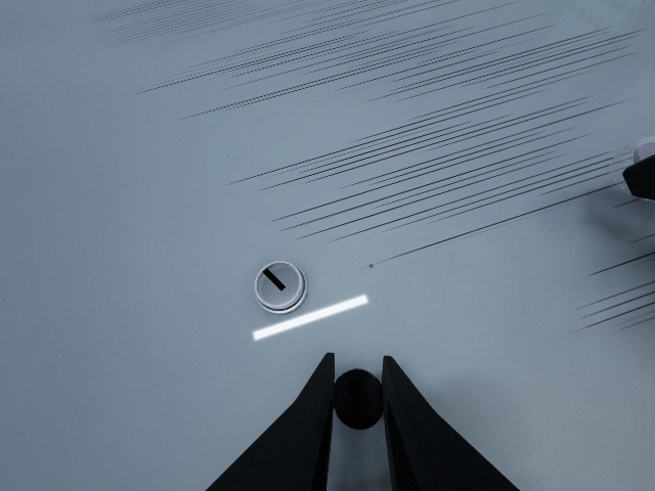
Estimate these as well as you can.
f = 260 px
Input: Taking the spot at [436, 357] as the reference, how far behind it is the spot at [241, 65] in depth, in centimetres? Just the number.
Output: 10.1
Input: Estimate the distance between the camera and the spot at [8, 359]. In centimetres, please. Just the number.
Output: 14.2
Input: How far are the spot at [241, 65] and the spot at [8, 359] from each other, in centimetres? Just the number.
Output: 25.7
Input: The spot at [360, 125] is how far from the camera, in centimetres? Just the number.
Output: 19.2
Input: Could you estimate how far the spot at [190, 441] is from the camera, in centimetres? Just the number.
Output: 12.1
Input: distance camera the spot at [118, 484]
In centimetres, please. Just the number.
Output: 11.7
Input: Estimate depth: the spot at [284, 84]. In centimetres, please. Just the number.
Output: 21.5
